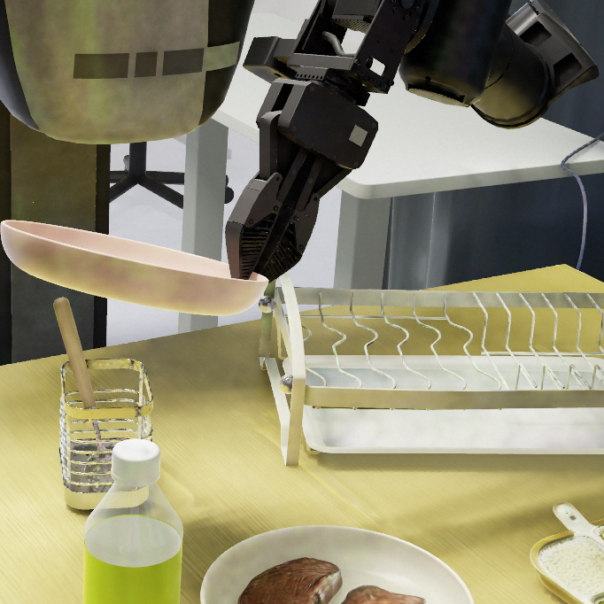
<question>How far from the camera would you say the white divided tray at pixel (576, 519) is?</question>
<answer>Approx. 1.22 m.</answer>
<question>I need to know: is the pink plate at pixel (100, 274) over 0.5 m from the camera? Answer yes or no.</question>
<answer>Yes.</answer>
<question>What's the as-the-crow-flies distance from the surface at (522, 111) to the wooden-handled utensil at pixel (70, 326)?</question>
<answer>Approx. 0.47 m.</answer>
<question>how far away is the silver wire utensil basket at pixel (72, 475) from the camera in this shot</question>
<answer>Approx. 1.24 m.</answer>
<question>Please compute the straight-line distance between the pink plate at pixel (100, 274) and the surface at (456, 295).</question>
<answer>Approx. 0.65 m.</answer>
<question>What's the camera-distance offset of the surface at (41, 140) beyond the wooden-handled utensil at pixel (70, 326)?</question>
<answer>Approx. 0.29 m.</answer>
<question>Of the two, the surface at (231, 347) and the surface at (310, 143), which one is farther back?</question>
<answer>The surface at (231, 347).</answer>
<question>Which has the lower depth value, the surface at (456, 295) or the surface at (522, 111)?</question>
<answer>The surface at (522, 111).</answer>
